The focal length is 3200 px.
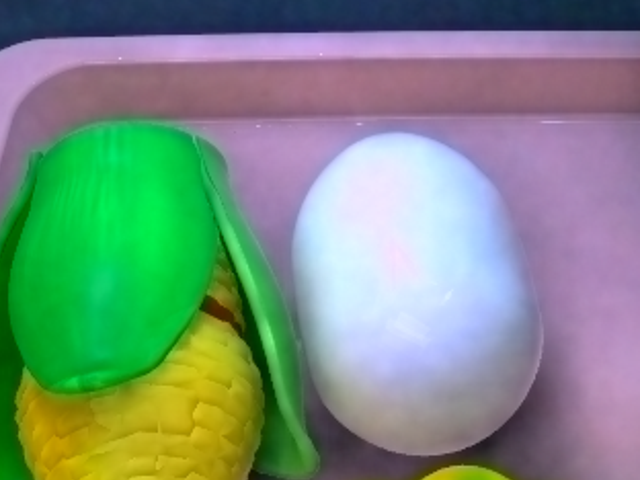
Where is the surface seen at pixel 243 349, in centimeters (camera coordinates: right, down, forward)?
(-1.2, 1.8, 51.1)

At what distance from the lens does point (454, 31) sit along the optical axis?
569mm

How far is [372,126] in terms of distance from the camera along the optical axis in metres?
0.571

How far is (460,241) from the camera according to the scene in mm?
510

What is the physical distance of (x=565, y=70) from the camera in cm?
56.6

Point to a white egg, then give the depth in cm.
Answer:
(398, 364), 50.3 cm

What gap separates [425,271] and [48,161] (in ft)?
0.227

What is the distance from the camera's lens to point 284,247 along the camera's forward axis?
1.825ft

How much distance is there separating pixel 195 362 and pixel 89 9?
112mm

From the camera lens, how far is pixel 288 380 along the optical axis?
511 millimetres

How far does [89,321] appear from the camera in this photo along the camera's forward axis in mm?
498

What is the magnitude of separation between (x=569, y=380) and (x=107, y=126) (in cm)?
8.9

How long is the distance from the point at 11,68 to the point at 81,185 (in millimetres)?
54

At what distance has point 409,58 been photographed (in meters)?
0.566

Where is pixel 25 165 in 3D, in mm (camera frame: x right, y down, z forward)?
(-52, -13, 562)
